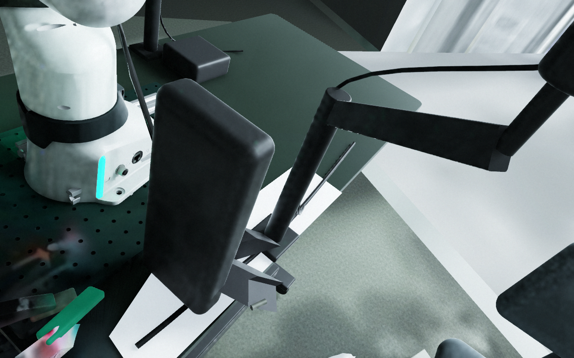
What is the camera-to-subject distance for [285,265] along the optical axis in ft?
5.922

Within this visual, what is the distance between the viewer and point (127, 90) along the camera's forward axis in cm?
77.6

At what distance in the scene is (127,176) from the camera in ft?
1.945

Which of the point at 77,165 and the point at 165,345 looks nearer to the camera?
the point at 165,345

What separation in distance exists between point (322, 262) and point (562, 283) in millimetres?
1315

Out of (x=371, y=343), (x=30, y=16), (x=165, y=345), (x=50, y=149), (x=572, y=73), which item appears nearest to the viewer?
(x=572, y=73)

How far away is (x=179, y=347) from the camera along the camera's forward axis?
458mm

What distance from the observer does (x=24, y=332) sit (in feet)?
1.350

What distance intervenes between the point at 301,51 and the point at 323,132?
2.593 ft

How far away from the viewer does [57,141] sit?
47.5 centimetres

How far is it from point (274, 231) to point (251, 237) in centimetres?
5.3

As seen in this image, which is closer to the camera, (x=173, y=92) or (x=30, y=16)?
(x=173, y=92)

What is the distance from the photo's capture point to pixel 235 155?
12.02 inches

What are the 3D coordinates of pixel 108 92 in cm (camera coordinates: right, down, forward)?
(-22.5, -10.9, 47.6)

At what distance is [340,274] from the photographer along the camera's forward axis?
1870 millimetres

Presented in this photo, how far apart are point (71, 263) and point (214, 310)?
7.48 inches

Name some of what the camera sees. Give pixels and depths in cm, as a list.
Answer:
- dark grey box [200,54]: 86.6 cm

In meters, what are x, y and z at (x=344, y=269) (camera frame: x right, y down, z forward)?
(0.287, 0.455, 1.897)
